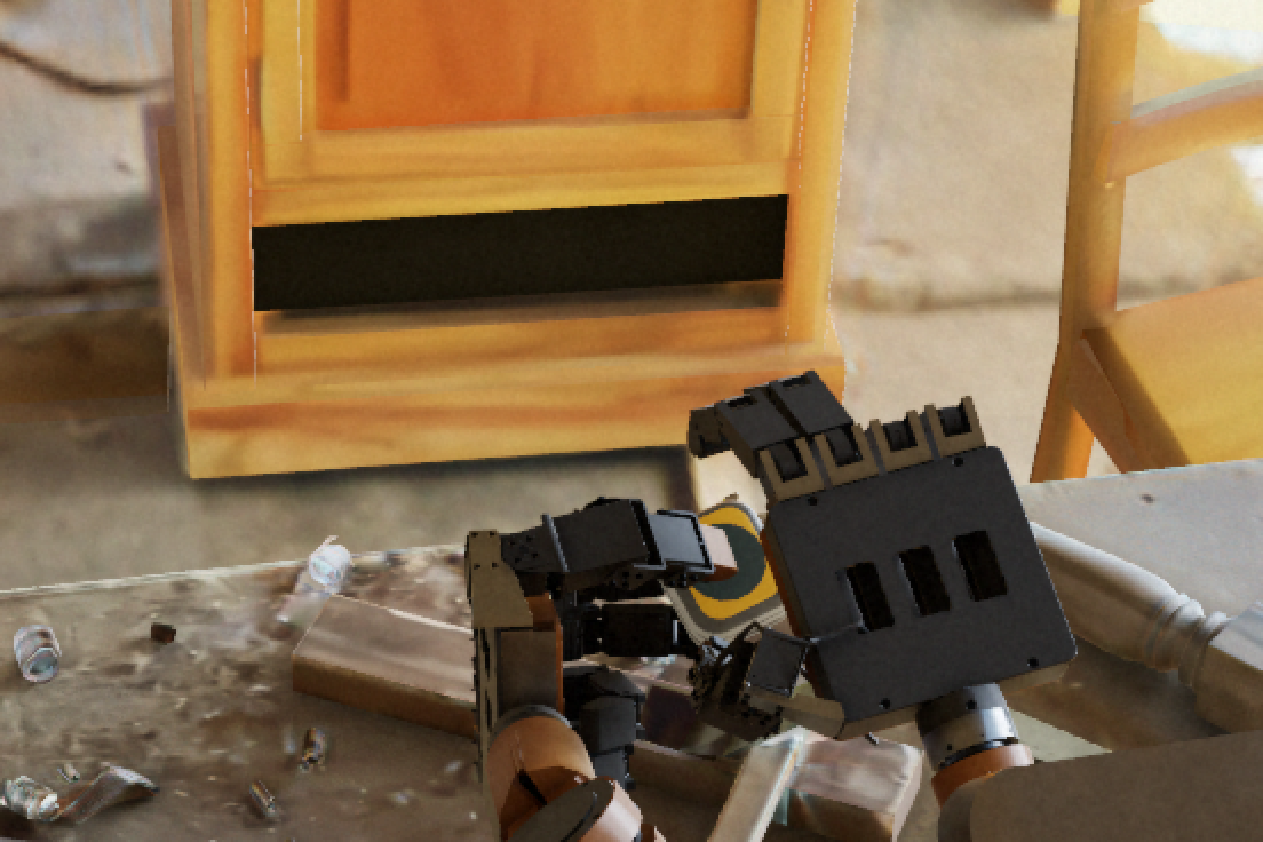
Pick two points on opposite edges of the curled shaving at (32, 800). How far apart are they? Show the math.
Physical size ≈ 3.7 cm
Opposite edges: (0, 784), (56, 812)
Size in the image = √((56 - 0)² + (812 - 784)²) = 63 px
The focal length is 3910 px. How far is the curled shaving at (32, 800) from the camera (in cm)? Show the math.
Depth = focal length · physical size / size in the image = 3910 · 3.7 / 63 = 229.6 cm
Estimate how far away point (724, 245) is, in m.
3.596
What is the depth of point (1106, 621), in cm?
240.1
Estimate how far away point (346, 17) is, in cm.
335.7
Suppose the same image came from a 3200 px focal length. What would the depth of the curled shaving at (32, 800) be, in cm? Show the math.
Depth = focal length · physical size / size in the image = 3200 · 3.7 / 63 = 187.9 cm
